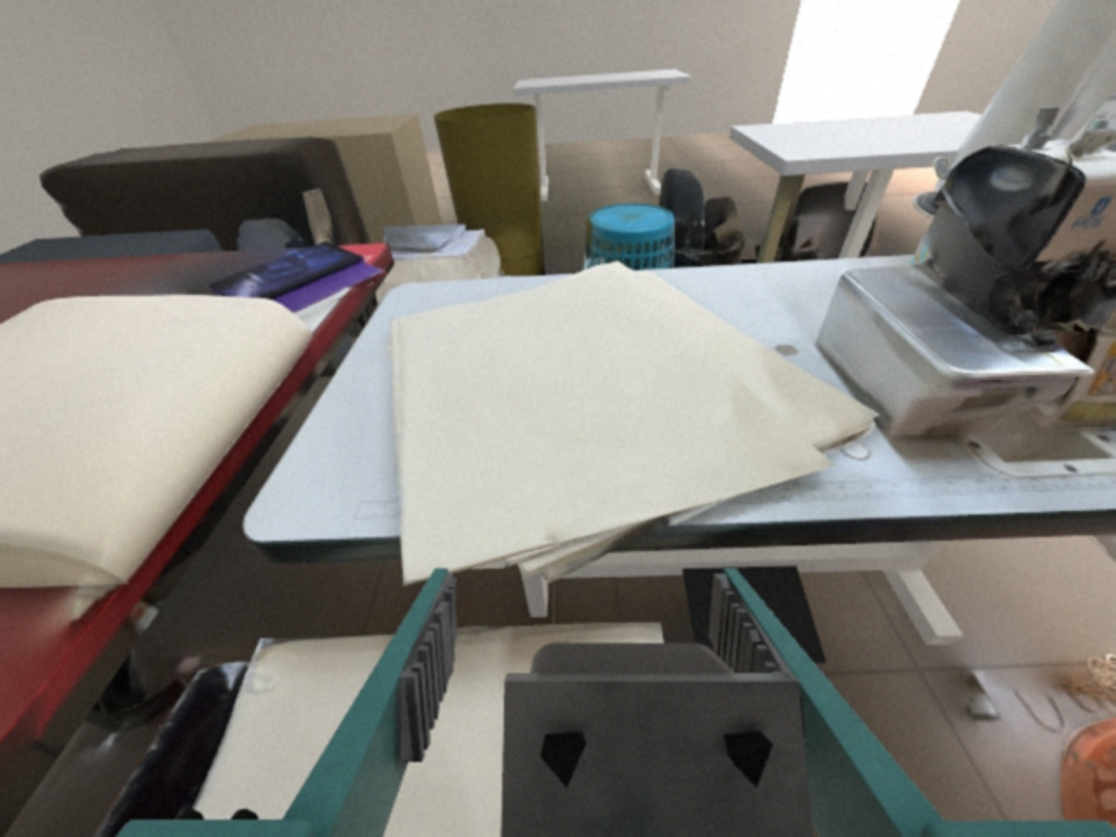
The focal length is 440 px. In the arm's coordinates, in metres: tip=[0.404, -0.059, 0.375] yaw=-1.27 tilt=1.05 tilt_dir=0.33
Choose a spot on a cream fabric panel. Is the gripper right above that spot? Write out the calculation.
Cream fabric panel: pixel (646, 414)
Going straight down, the gripper lands at: (590, 782)
Error right in the image ≈ 0.075 m
Error up in the image ≈ 0.281 m
Image right, in the arm's axes = (cos(yaw), sin(yaw)) = (cos(-1.27), sin(-1.27)) = (0.296, -0.955)
Image up, in the arm's axes = (-sin(yaw), cos(yaw)) = (0.955, 0.296)
Move = error right × image right + error up × image up = 0.075 × (0.296, -0.955) + 0.281 × (0.955, 0.296) = (0.291, 0.012) m
Goal = tip + move = (0.404, -0.059) + (0.291, 0.012) = (0.695, -0.047) m
Distance to move = √(0.291² + 0.012²) = 0.291 m
Lined up (within 0.02 m)? 0.291 ≥ 0.02, so no
